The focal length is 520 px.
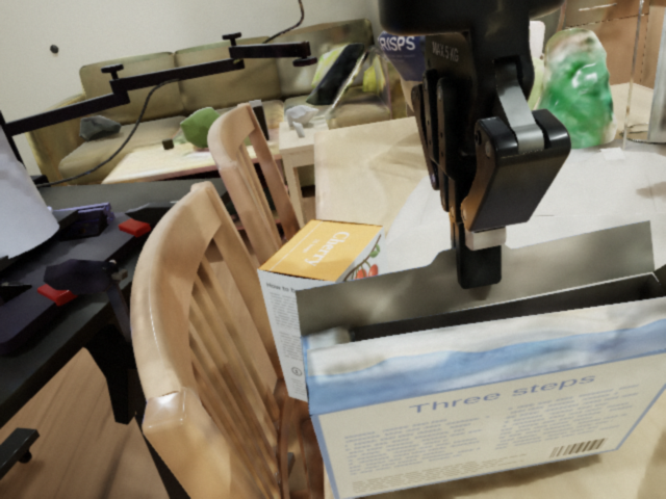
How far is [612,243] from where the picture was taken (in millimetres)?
276

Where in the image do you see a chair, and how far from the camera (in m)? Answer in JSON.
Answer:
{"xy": [259, 231], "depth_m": 0.799}

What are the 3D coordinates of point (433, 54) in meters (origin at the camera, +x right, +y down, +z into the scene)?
(0.047, -0.091, 0.244)

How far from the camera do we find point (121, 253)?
66.2cm

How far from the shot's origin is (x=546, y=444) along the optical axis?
32.3 cm

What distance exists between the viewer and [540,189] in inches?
7.98

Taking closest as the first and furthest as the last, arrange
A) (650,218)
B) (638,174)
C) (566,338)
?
(566,338), (650,218), (638,174)

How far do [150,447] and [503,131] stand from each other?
769 millimetres

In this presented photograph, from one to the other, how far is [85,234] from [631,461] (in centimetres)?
66.3

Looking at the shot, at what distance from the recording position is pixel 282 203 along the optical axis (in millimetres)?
1235

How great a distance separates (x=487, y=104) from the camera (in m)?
0.196

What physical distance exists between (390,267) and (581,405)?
284mm

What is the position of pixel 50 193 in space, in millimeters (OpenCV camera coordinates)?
(-525, -104, 973)

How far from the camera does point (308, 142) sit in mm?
2012

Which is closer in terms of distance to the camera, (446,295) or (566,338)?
(566,338)

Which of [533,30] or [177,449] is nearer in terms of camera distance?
[177,449]

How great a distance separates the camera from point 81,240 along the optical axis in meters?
0.700

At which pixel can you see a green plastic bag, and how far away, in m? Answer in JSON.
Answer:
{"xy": [593, 112], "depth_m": 0.869}

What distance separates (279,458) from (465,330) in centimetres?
53.5

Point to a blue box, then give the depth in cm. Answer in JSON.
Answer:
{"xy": [569, 398], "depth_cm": 27.8}
